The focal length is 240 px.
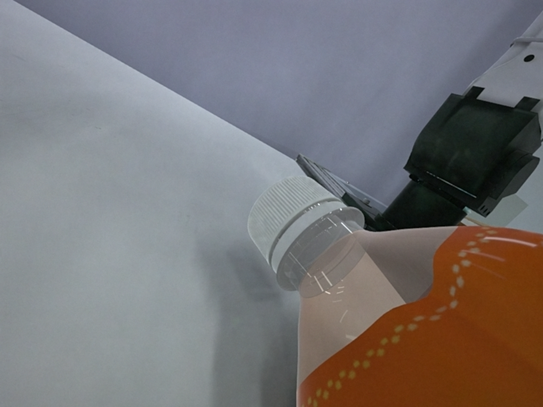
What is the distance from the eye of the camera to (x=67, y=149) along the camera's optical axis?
0.100 meters

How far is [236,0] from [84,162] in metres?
0.447

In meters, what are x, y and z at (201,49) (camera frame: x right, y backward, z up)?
(-0.125, -0.424, 0.277)

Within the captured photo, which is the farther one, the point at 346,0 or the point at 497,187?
the point at 346,0

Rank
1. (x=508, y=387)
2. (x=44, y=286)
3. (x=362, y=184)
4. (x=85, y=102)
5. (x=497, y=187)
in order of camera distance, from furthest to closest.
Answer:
(x=362, y=184)
(x=497, y=187)
(x=85, y=102)
(x=44, y=286)
(x=508, y=387)

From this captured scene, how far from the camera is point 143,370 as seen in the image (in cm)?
5.0

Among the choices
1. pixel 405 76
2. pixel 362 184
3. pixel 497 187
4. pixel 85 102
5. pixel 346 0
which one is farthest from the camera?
pixel 362 184

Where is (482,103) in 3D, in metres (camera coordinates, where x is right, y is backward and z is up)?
(0.179, -0.199, 0.085)

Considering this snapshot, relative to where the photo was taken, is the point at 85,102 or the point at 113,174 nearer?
the point at 113,174

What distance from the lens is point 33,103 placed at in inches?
4.57

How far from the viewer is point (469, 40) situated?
1.564 ft

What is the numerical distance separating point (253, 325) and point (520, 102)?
0.256 meters

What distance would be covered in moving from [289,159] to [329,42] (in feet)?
0.781

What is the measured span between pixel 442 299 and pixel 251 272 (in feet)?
0.238

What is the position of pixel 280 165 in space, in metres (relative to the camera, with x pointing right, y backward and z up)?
(0.012, -0.325, 0.052)

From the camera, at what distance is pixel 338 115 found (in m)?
0.507

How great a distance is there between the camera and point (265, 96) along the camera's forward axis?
1.547ft

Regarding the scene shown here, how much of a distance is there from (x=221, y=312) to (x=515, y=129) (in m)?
0.245

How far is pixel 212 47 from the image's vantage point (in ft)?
1.395

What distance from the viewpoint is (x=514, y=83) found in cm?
18.9

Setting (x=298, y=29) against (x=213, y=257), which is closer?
(x=213, y=257)

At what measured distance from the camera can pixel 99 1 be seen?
37.8 cm

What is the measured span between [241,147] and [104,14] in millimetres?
352
